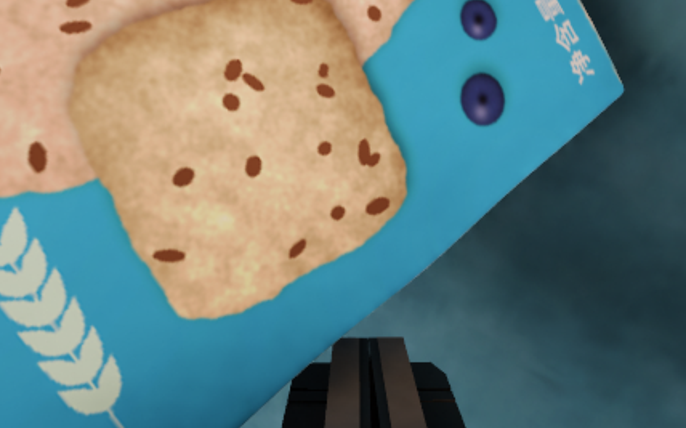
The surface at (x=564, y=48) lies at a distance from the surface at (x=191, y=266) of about 8 cm.
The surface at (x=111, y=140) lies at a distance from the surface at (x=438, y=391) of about 7 cm.
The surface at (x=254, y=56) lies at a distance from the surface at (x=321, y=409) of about 6 cm.
